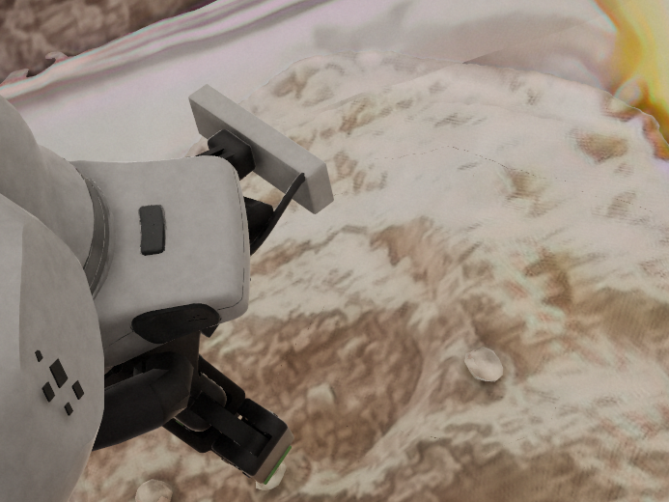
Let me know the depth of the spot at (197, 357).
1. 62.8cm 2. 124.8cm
1
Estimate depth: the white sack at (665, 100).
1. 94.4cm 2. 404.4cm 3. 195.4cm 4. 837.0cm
1
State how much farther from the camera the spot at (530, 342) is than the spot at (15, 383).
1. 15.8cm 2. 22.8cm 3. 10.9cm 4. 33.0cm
4
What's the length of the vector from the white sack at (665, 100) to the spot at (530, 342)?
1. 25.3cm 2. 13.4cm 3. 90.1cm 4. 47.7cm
1
